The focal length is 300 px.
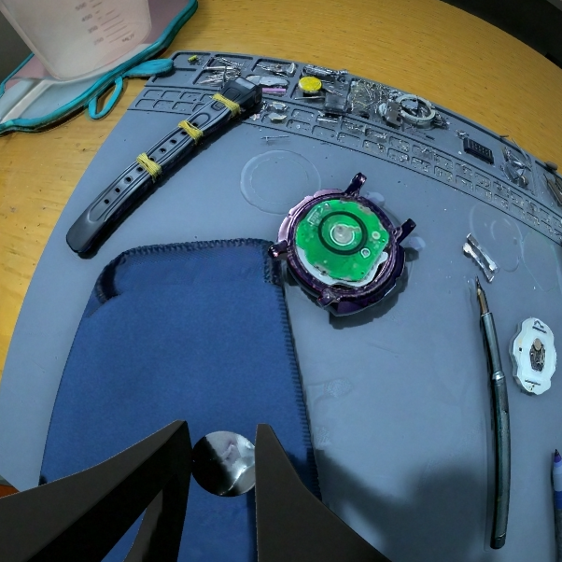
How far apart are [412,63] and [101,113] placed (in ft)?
0.788

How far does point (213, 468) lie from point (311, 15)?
1.085 feet

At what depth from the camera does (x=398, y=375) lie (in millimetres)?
122

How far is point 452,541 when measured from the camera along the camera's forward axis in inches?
3.82

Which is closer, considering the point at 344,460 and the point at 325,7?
the point at 344,460

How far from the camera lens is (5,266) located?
0.132 metres

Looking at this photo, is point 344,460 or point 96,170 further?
point 96,170

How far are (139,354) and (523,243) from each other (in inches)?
8.53

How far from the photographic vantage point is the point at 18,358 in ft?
0.382

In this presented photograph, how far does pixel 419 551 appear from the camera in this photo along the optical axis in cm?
9.7

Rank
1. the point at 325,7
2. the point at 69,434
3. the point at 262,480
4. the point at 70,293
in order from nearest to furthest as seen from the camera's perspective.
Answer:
the point at 262,480 < the point at 69,434 < the point at 70,293 < the point at 325,7

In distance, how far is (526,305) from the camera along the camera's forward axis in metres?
0.133

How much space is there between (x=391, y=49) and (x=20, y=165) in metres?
0.309

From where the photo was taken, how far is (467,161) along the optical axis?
15.4cm

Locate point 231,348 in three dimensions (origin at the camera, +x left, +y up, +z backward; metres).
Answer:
(0.020, -0.028, -0.120)

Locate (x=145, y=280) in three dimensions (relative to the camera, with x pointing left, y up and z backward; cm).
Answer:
(5.8, 0.0, -12.1)

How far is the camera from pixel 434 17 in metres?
0.227
